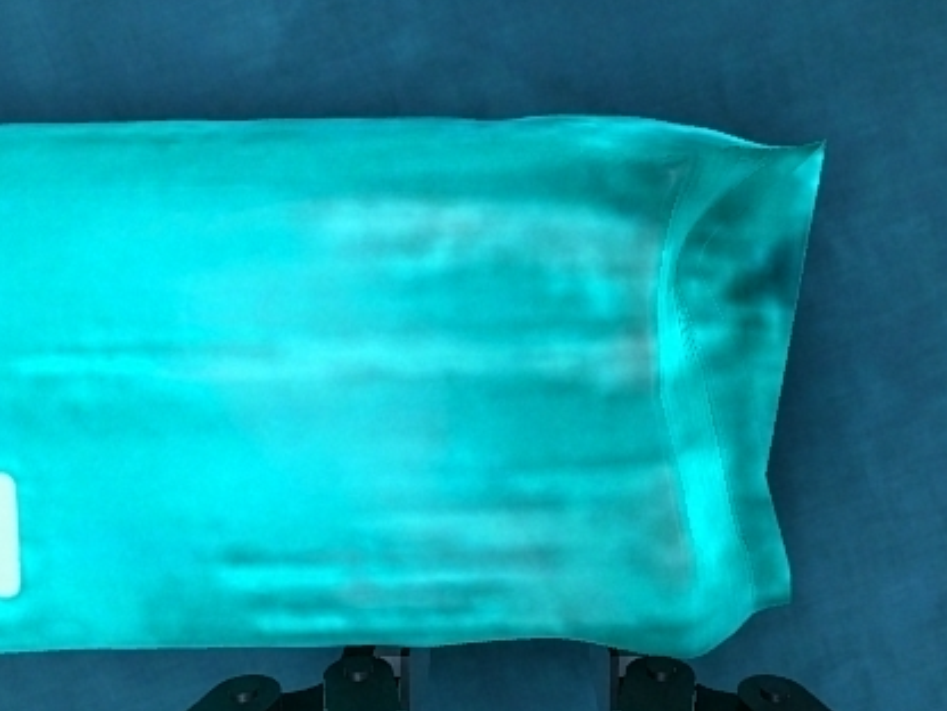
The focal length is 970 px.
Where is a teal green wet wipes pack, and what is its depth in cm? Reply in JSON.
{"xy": [92, 285], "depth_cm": 15.8}
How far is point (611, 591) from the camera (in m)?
0.169
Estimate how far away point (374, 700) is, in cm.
16.0
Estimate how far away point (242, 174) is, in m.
0.160
